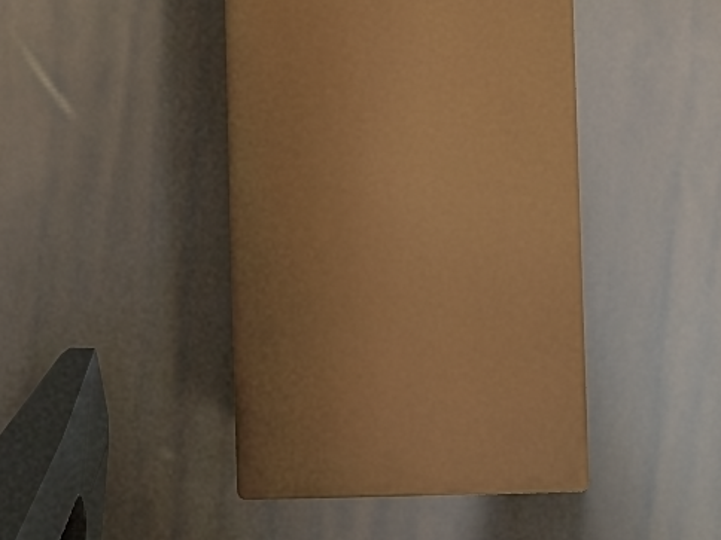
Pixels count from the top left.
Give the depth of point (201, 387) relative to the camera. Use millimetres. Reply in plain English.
Point (201, 387) lies at roughly 195 millimetres from the camera.

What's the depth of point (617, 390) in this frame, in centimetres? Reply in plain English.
The distance from the camera to point (617, 390) is 19.7 centimetres.

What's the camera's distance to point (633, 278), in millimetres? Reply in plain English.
The camera is separated from point (633, 278) by 197 millimetres.

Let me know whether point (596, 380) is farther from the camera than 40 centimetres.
no

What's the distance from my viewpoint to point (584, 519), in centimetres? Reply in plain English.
Point (584, 519) has a depth from the camera of 19.7 centimetres.

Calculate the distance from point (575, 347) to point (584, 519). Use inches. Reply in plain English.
Between point (575, 347) and point (584, 519), the distance is 2.5 inches.

